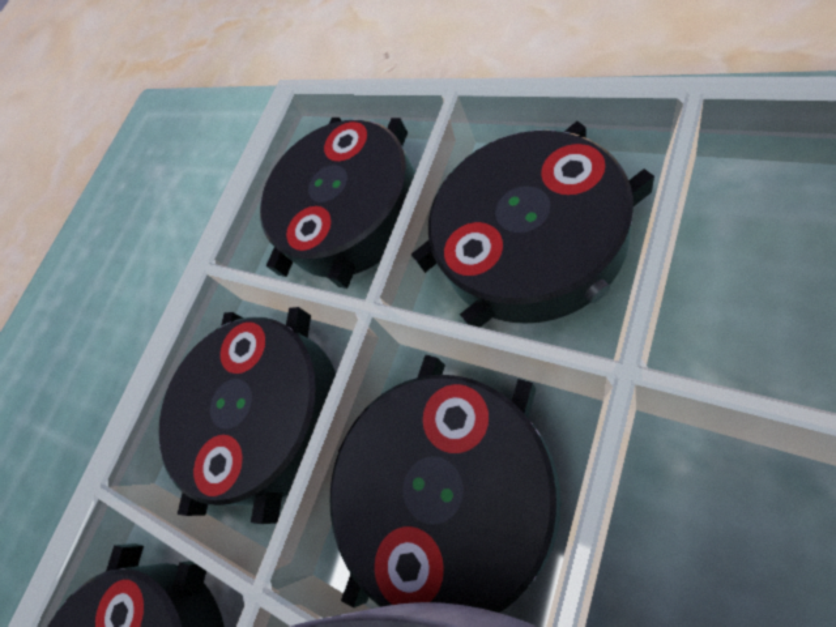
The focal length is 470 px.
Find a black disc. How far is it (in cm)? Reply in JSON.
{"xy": [426, 533], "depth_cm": 8.6}
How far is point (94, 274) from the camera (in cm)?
17.4
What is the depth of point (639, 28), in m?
0.14
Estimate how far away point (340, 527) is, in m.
0.09
